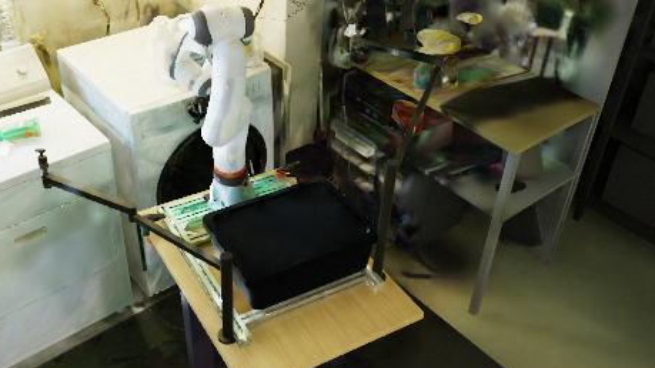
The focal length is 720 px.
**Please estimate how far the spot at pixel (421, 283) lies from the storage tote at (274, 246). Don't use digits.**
One hundred forty-nine centimetres.

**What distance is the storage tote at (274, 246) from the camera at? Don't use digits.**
Two hundred twenty-one centimetres.

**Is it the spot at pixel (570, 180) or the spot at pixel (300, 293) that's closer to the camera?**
The spot at pixel (300, 293).

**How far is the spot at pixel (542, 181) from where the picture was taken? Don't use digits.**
Three hundred twenty-six centimetres.

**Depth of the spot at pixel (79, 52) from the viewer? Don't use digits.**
Three hundred eight centimetres.

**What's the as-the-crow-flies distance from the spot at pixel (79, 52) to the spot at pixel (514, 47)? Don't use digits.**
One hundred ninety-eight centimetres.

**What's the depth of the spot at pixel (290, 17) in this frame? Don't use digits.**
Three hundred eight centimetres.

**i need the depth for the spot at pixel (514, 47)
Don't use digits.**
Three hundred thirty-six centimetres.

